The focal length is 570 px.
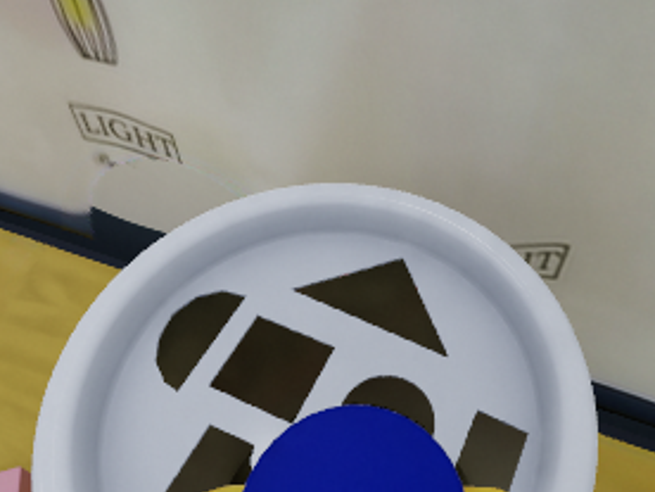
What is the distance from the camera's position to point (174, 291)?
0.234 meters

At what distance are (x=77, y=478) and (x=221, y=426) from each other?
1.75 inches

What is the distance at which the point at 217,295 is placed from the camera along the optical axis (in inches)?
10.61

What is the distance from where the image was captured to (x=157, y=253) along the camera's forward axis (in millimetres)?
226

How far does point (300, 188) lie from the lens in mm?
241

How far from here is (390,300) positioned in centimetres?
29.5

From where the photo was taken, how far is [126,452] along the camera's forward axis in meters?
0.196

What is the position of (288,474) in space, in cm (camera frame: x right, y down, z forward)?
(-0.4, 2.9, 7.2)

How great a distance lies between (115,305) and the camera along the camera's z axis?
0.214 meters

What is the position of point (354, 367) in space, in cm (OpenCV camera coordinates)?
(1.2, 4.5, 20.7)

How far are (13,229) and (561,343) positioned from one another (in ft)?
1.683

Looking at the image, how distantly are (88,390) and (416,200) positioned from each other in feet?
0.453

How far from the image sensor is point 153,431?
200 millimetres
